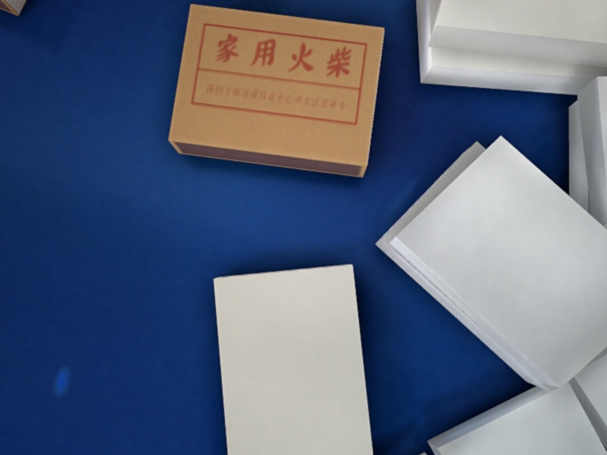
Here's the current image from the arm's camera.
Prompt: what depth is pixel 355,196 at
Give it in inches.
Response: 7.5

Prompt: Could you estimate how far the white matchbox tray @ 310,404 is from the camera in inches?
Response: 6.7

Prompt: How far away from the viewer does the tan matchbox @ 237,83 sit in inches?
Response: 7.0

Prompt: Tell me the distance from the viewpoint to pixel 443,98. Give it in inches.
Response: 7.6

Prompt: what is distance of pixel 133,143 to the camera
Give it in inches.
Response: 7.6

